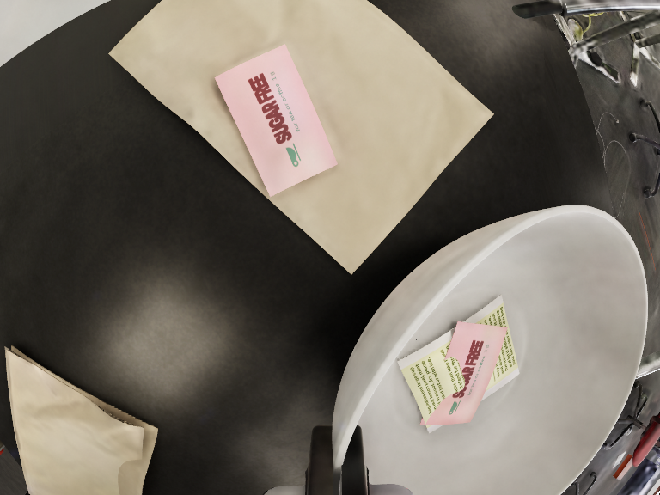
the pink sweetener packet located at (291,132) depth estimate (m)	0.129
depth to the yellow paper packet located at (419,375) (m)	0.142
the brown paper located at (135,476) distance from viewpoint (m)	0.132
the point at (75,169) range from camera (m)	0.119
the point at (432,393) depth value (m)	0.145
